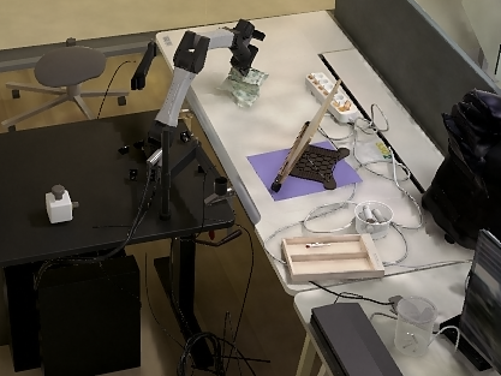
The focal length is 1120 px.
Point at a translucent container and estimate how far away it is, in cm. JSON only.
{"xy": [421, 326], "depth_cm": 305.3}
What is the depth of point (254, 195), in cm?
374.5
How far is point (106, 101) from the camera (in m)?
5.536
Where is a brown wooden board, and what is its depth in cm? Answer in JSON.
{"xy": [308, 161], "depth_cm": 388.1}
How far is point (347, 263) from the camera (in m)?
3.442
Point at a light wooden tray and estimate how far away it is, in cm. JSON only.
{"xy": [361, 263], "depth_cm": 344.1}
